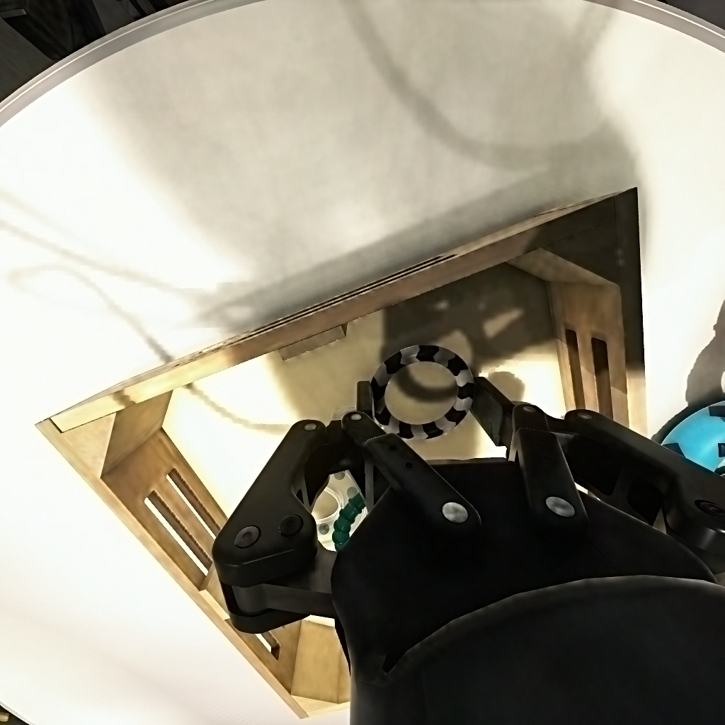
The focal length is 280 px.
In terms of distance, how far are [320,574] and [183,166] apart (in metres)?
0.191

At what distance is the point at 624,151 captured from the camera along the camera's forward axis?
0.147 meters

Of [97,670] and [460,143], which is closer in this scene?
[460,143]

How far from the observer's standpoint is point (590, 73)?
136 mm

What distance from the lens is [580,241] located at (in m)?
0.111

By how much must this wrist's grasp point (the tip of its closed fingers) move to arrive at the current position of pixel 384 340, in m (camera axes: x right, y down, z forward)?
(-0.020, -0.030, 0.008)

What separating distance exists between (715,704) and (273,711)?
0.497 meters

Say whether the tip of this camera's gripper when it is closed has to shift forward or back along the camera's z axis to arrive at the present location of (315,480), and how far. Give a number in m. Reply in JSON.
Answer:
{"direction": "back", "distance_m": 0.053}

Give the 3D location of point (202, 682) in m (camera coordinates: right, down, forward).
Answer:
(-0.173, 0.345, 0.303)

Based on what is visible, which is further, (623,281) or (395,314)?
(395,314)

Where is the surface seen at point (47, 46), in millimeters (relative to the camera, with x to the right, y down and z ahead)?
(-175, -175, 156)

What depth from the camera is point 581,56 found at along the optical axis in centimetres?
13.4

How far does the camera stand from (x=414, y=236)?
0.523 feet

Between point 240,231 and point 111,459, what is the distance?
0.140 meters

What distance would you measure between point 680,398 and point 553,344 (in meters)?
0.110

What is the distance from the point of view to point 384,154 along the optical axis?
0.146 meters

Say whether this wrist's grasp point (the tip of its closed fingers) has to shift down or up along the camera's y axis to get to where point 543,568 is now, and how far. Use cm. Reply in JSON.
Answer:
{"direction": "down", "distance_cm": 2.7}

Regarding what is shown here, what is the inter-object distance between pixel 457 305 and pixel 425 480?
120mm

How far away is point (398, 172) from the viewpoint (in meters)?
0.149

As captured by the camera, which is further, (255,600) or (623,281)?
(623,281)

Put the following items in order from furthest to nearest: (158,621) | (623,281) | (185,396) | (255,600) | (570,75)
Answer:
(158,621) → (185,396) → (570,75) → (623,281) → (255,600)

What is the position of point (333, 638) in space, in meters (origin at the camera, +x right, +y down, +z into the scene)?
(-0.027, 0.254, 0.259)

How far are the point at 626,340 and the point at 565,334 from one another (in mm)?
40

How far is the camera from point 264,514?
73 mm

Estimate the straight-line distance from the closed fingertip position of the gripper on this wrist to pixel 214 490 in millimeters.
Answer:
171

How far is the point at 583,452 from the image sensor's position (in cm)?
11.0

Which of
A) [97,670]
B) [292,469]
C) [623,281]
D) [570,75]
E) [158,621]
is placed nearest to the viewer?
[292,469]
